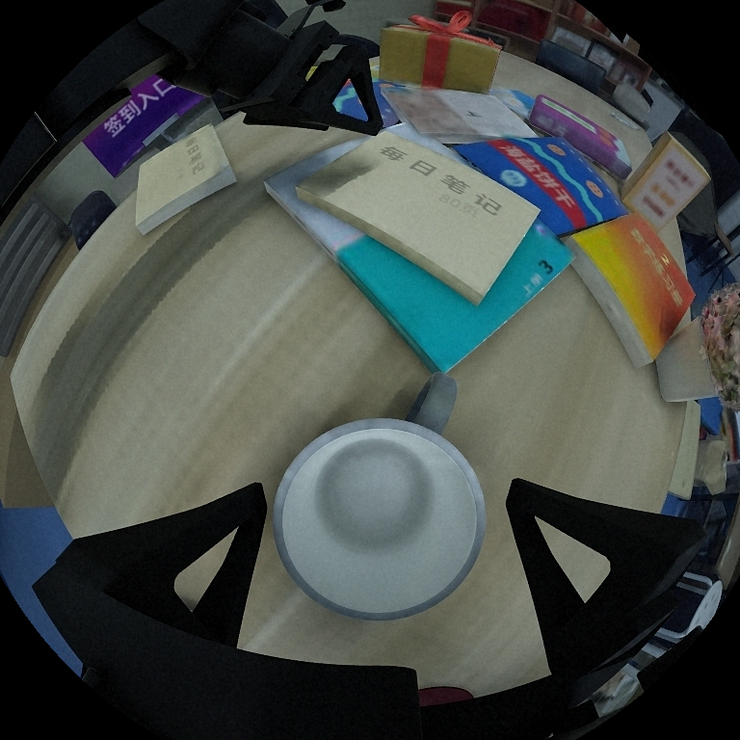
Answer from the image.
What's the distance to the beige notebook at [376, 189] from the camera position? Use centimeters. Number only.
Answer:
22.1
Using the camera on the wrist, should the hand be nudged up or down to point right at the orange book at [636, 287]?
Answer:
up
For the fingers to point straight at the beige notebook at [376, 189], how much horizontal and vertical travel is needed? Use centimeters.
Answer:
left by 0.2 / up by 16.9
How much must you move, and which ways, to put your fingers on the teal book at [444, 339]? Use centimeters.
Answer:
right by 4.5 / up by 4.3 / forward by 11.2
